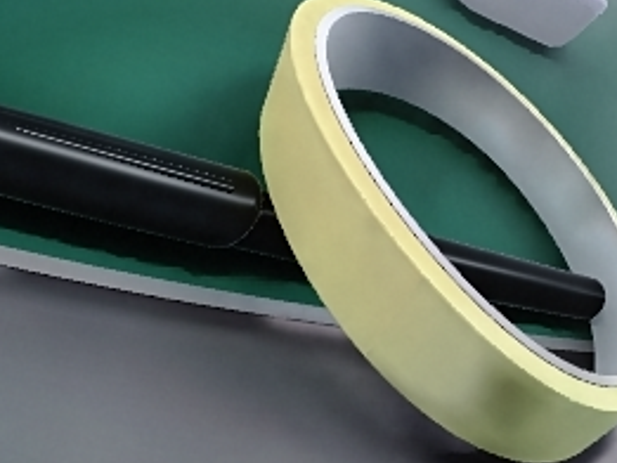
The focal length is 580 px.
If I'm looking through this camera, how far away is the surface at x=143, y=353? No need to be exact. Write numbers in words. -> three inches
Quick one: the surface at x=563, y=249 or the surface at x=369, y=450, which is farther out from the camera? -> the surface at x=563, y=249
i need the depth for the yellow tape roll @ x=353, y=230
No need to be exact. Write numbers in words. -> three inches
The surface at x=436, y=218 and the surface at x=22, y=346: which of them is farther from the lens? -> the surface at x=436, y=218
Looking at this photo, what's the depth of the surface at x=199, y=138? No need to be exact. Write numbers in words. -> four inches
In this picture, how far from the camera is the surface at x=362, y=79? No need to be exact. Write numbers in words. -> five inches
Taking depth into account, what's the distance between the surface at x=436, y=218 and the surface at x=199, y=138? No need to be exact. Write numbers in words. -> two inches
